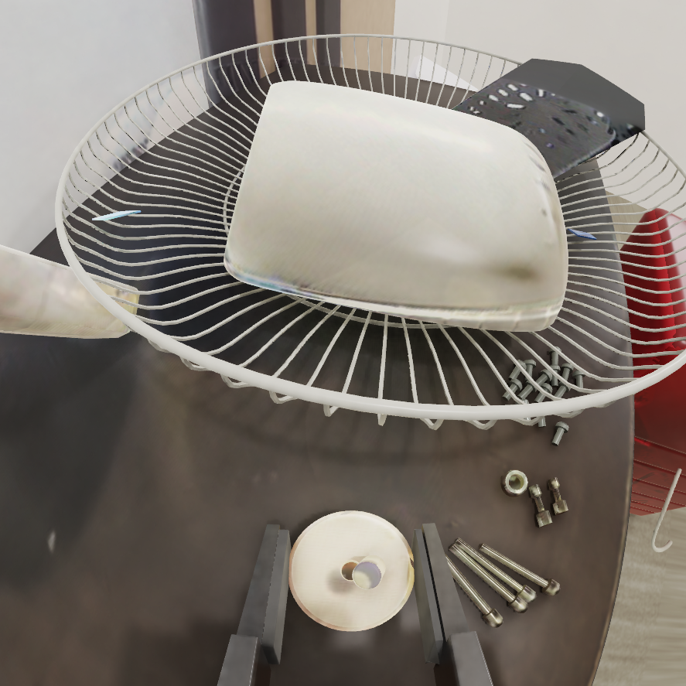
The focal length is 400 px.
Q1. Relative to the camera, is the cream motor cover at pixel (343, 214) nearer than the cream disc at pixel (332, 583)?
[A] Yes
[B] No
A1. B

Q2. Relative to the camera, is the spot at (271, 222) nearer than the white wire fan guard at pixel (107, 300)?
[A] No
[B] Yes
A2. A

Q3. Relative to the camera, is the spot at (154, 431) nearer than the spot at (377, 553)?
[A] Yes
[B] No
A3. B

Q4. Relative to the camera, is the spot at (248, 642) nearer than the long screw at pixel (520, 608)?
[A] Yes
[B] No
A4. A

